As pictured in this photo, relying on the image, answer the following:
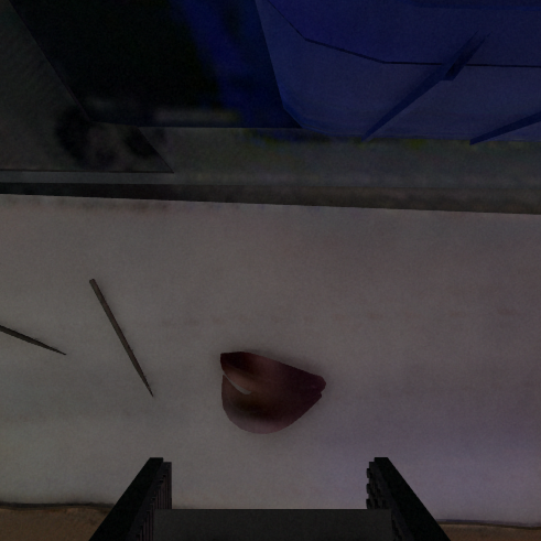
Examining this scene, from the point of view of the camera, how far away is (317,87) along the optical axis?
194 mm

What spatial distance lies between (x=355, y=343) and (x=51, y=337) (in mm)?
143

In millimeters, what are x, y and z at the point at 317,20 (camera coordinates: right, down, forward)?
(11, -57, 133)

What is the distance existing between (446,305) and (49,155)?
7.92 inches

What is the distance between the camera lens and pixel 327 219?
27.6 cm

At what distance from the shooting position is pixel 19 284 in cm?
27.5

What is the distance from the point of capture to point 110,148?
276mm

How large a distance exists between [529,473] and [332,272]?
0.434 ft

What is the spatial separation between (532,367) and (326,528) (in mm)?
241

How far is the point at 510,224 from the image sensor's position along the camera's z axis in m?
0.28

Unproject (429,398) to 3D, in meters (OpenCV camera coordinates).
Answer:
(0.075, 0.060, 0.276)

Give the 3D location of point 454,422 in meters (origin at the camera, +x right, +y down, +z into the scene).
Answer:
(0.087, 0.072, 0.276)

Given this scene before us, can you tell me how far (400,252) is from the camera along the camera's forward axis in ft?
0.91

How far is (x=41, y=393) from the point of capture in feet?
0.90

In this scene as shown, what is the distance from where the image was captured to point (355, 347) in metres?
0.28

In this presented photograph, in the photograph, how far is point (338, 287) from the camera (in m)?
0.28

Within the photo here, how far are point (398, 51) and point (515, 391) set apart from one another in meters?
0.20
